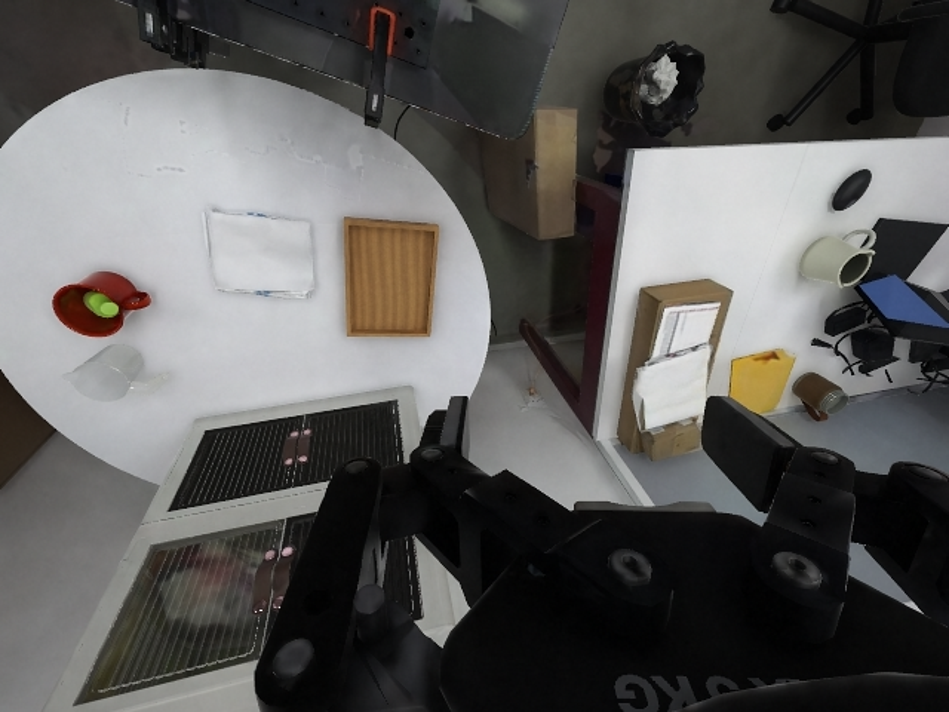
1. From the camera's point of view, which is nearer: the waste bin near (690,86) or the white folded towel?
the white folded towel
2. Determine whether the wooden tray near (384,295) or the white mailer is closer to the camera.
the wooden tray
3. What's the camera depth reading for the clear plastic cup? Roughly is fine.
about 74 centimeters
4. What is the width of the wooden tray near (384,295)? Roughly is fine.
about 15 centimeters
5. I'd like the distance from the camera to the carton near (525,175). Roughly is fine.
about 113 centimeters
